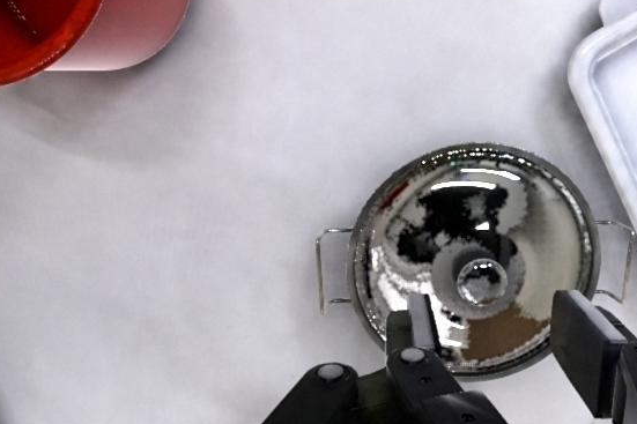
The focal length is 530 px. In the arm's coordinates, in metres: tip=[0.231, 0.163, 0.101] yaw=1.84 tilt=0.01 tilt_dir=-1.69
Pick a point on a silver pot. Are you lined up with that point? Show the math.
Silver pot: pixel (590, 295)
Spot straight below the gripper: (475, 289)
Offset right in the image ≈ 0.050 m
Offset up in the image ≈ -0.011 m
Image right, in the arm's axes = (cos(yaw), sin(yaw)) = (cos(1.84), sin(1.84)) = (-0.266, 0.964)
Image up, in the arm's axes = (-sin(yaw), cos(yaw)) = (-0.964, -0.266)
Move = offset right × image right + offset up × image up = 0.050 × (-0.266, 0.964) + (-0.011) × (-0.964, -0.266) = (-0.003, 0.051) m
New position = tip + move = (0.231, 0.163) + (-0.003, 0.051) = (0.228, 0.214) m
Distance to move = √((-0.003)² + 0.051²) = 0.051 m
Lined up (within 0.02 m)? 0.051 ≥ 0.02, so no
